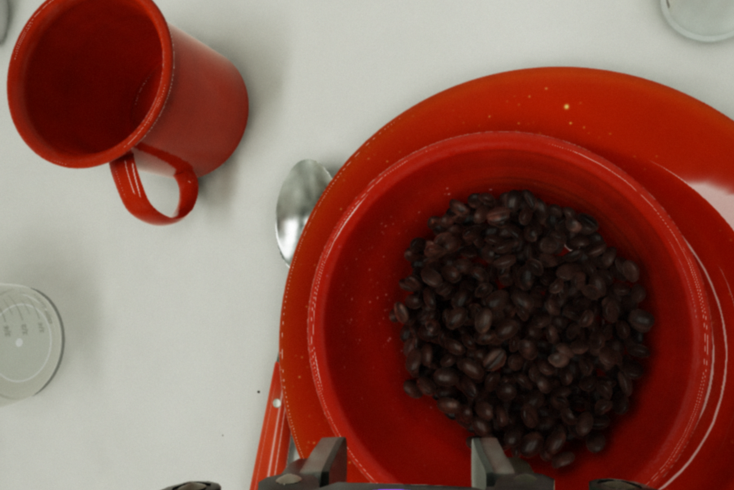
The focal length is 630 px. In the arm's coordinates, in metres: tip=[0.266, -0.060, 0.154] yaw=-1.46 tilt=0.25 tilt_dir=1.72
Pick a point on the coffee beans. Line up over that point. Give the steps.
Coffee beans: at (495, 332)
Going straight down, the gripper lands at: (476, 394)
Gap right in the picture ≈ 0.009 m
Gap up in the picture ≈ 0.028 m
Picture right, in the arm's axes = (cos(yaw), sin(yaw)) = (cos(-1.46), sin(-1.46)) = (0.111, -0.994)
Picture up, in the arm's axes = (-sin(yaw), cos(yaw)) = (0.994, 0.111)
Move = gap right × picture right + gap up × picture up = 0.009 × (0.111, -0.994) + 0.028 × (0.994, 0.111) = (0.029, -0.006) m
Target = tip + move = (0.266, -0.060) + (0.029, -0.006) = (0.295, -0.066) m
Length of the move = √(0.029² + (-0.006)²) = 0.030 m
Already lined up (within 0.02 m)? 0.030 ≥ 0.02, so no
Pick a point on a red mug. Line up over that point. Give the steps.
Red mug: at (63, 81)
Going straight down, the gripper lands at: (476, 394)
Gap right in the picture ≈ -0.207 m
Gap up in the picture ≈ 0.155 m
Picture right, in the arm's axes = (cos(yaw), sin(yaw)) = (cos(-1.46), sin(-1.46)) = (0.111, -0.994)
Picture up, in the arm's axes = (-sin(yaw), cos(yaw)) = (0.994, 0.111)
Move = gap right × picture right + gap up × picture up = -0.207 × (0.111, -0.994) + 0.155 × (0.994, 0.111) = (0.131, 0.223) m
Target = tip + move = (0.266, -0.060) + (0.131, 0.223) = (0.397, 0.163) m
Length of the move = √(0.131² + 0.223²) = 0.259 m
Already lined up (within 0.02 m)? 0.259 ≥ 0.02, so no
